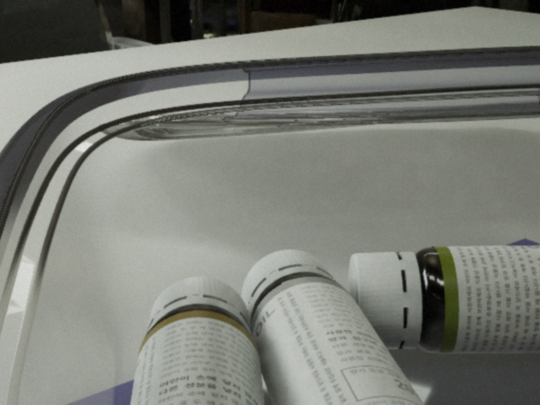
> Tell me how far into the scene pixel 143,365 sits, measured from the camera. Measure in metres.
Its depth is about 0.148 m.
> Check: pixel 487,22 nearer than 0.3 m to camera?
no
> From pixel 487,22, how far is pixel 143,365, in metres?
I'd say 0.616 m.
> Which is farther out, pixel 421,333 or pixel 368,23?
It would be pixel 368,23.
> For this image, is pixel 447,346 less than 0.36 m away from the camera?
yes
